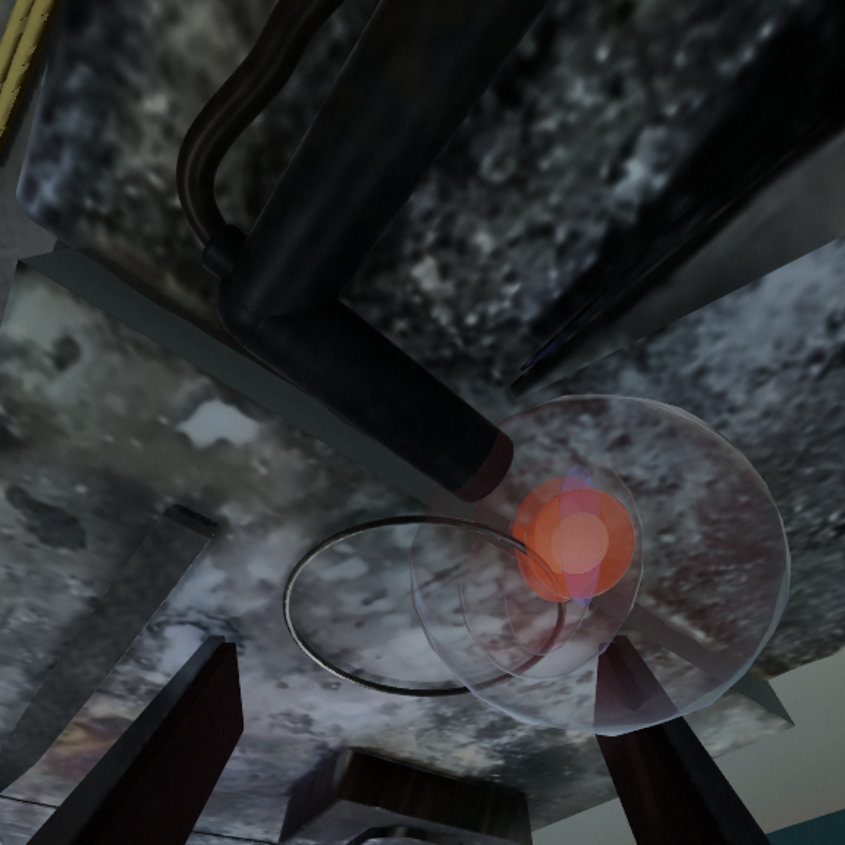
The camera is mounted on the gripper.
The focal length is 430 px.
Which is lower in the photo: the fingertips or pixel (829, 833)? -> pixel (829, 833)
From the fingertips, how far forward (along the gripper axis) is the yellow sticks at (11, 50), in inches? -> approximately 6 in
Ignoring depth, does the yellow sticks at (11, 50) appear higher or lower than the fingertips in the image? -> higher
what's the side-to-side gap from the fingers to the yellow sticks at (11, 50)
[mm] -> left: 201 mm
